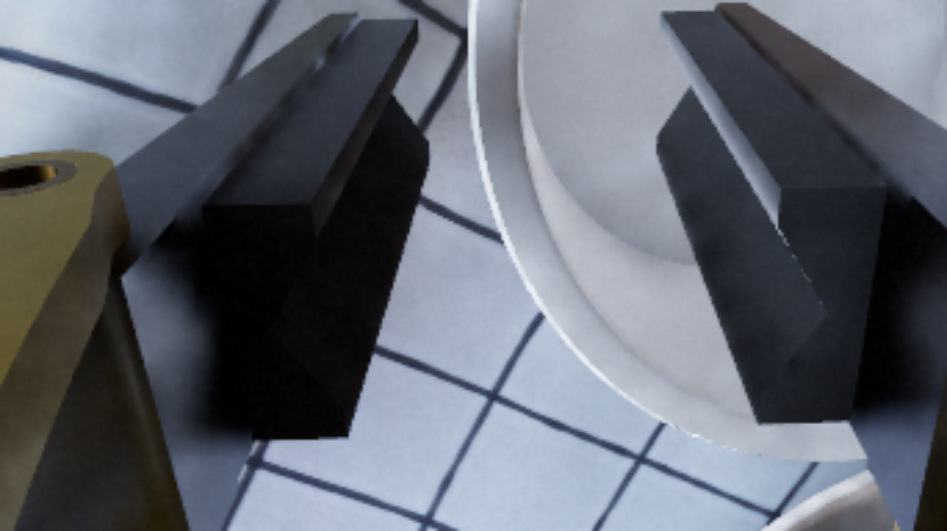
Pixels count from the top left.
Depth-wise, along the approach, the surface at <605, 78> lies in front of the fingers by 3.3 in.
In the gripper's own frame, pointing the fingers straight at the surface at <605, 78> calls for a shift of 0.6 in right and 0.8 in down.
